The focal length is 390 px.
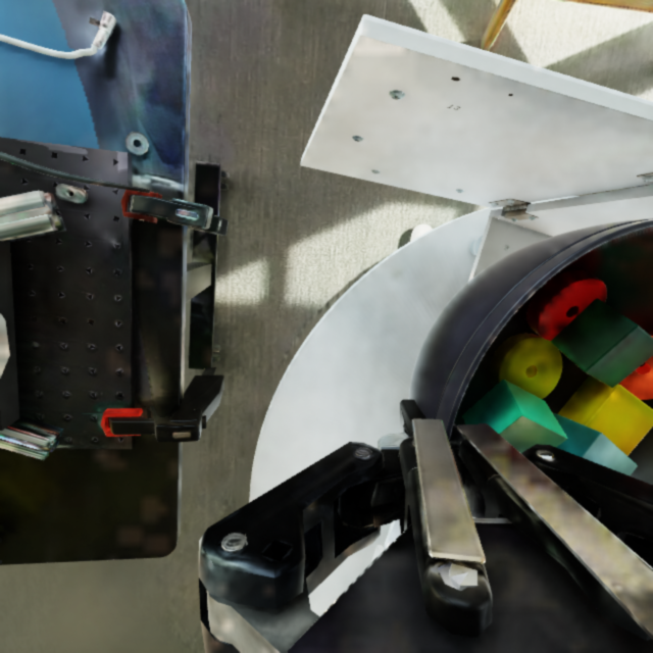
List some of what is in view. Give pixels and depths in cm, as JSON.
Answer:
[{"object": "small oval hardware", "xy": [79, 195], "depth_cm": 35.6}, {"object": "black bowl", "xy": [473, 307], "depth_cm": 14.3}, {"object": "red wheel", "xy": [568, 295], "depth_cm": 17.9}, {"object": "green block", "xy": [603, 331], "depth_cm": 17.7}]

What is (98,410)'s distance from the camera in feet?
1.329

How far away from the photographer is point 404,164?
367 mm

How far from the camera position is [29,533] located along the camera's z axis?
0.433m

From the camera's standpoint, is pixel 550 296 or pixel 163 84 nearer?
pixel 550 296

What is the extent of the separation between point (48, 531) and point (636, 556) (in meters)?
0.554

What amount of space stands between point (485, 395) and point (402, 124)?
188mm

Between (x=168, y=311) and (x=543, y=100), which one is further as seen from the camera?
(x=168, y=311)

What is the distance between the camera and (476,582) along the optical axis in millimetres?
65

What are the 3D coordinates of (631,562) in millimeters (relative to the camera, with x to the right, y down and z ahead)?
(51, 40, 65)

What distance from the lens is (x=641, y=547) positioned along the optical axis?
0.101m

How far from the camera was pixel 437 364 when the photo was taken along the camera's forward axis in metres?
0.147

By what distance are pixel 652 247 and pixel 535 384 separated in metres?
0.078

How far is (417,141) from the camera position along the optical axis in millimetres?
294

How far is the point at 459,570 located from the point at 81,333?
0.417 meters

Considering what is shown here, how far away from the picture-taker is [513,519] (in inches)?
3.42

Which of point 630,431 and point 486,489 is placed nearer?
point 486,489

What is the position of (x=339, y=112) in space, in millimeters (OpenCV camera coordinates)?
(9, -146, 264)
